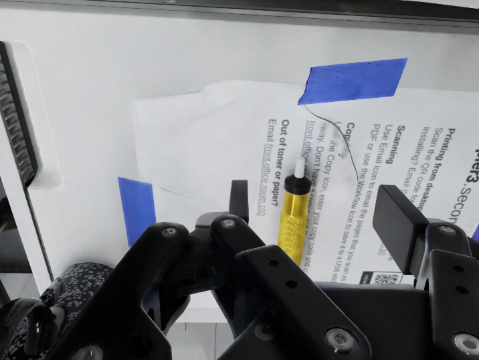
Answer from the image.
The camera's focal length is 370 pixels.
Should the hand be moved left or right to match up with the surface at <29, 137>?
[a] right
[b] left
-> b
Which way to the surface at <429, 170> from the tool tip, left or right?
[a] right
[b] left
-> a
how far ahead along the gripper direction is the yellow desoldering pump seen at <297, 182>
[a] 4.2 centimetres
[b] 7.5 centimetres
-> b
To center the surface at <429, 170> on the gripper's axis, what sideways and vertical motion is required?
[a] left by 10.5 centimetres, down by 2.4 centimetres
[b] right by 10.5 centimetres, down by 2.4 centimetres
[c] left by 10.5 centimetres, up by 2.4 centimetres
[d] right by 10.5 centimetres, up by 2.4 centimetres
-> b
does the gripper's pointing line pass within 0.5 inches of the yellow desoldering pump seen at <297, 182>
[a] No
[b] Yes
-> a
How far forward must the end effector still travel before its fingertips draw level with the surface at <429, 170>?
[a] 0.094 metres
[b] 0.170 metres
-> a
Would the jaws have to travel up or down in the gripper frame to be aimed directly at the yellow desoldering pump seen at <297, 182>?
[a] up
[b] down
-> b
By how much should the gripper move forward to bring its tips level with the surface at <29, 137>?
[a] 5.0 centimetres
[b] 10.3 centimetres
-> b
